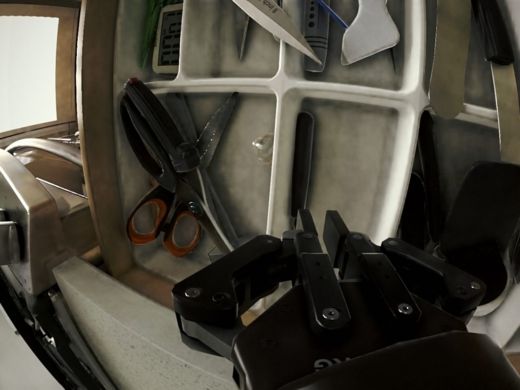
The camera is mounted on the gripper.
To center the gripper on the black handled shears @ (155, 123), go left or right? Answer in a sentence. Answer: To line up with the black handled shears @ (155, 123), the gripper must shift left.
wrist cam: the black handled shears @ (155, 123) above or below the jaws' center line, how far
Round it. Answer in a sentence. Answer: In the eye-in-hand camera, the up/down gap between the gripper's aim and the black handled shears @ (155, 123) is 6 cm up.
How far does the hand have to reach forward to get level with the black handled utensil @ (299, 189)? Round it. Answer in a sentence. Answer: Looking down the gripper's axis, the fingertips are behind the black handled utensil @ (299, 189) by 6 cm.
Robot, is the point at (159, 45) under 13 cm from your finger tips? (yes/no) Answer: No
Measure the sideways offset of the point at (124, 240) from the jaws. Round it. Answer in a sentence. Answer: With respect to the gripper tips, the lateral displacement of the point at (124, 240) is 22 cm to the left.
The gripper should point straight at the point at (333, 89). How far must it move in each in-plane direction? Round it. Answer in a sentence. Answer: The alignment correction needed for the point at (333, 89) in the tool frame is 1 cm to the right and 9 cm up.
Determine the vertical component, in the gripper camera image, of the point at (124, 240)'s offset from the gripper's pointing line. Round it. Answer in a sentence. Answer: The gripper's vertical error to the point at (124, 240), expressed in its own frame, is 8 cm down.
Teleop check — nudging the hand 7 cm forward, would it still be short of the black handled shears @ (155, 123)? (yes/no) Answer: No
